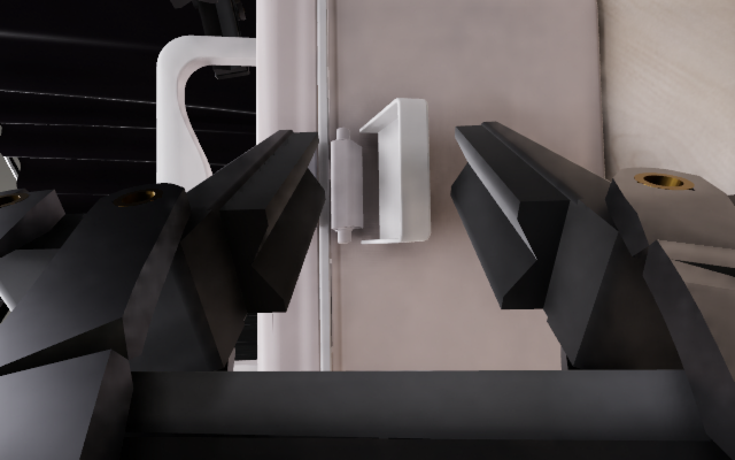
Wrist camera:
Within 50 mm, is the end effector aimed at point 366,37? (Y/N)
Y
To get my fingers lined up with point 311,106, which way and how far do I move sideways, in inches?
1 in to the left
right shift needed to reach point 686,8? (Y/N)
Y
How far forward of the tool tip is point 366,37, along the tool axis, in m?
0.06 m
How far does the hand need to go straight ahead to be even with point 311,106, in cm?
4 cm
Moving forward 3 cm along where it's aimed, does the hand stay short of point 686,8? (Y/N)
Y
